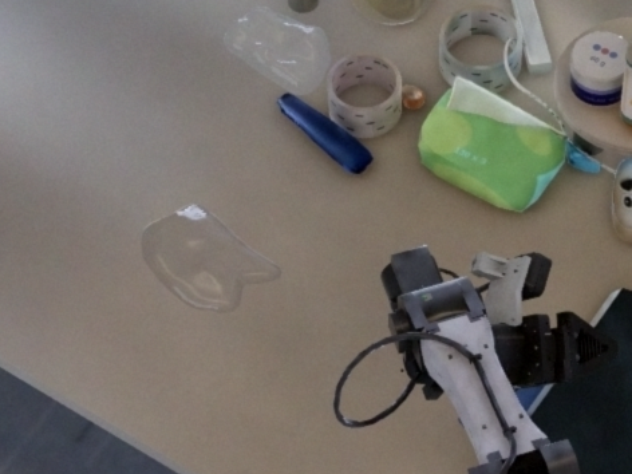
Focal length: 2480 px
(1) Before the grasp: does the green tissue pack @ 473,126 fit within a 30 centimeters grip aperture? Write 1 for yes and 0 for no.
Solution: 1
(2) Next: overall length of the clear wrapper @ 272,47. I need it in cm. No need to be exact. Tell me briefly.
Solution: 12 centimeters.
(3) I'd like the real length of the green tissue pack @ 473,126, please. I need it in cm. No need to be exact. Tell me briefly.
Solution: About 16 centimeters.
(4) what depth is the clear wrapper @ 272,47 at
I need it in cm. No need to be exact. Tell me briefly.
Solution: Roughly 295 centimeters.
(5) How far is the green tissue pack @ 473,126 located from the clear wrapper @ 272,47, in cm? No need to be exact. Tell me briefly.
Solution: It's about 28 centimeters.
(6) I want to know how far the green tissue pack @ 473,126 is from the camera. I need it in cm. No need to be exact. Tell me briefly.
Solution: I'd estimate 281 centimeters.
